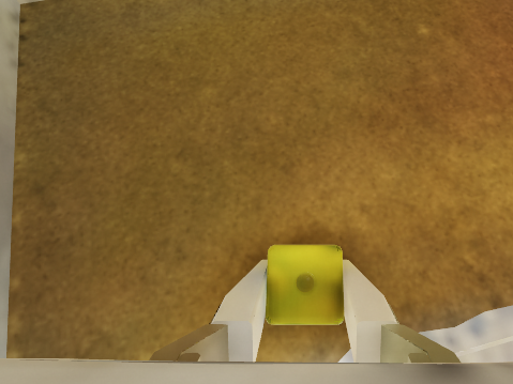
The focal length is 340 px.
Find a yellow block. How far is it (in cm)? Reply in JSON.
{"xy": [290, 290], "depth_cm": 15.3}
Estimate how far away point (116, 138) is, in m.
0.226
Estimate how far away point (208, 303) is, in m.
0.193
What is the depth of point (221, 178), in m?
0.218
